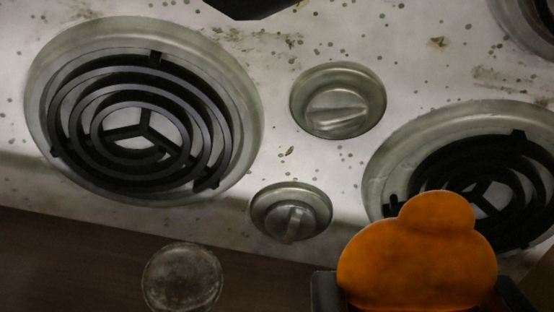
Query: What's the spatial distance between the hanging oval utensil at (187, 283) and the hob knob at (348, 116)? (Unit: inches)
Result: 5.0 in
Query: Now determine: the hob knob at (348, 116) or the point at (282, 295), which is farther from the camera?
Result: the point at (282, 295)
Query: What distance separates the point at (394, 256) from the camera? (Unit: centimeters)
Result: 14.4 cm
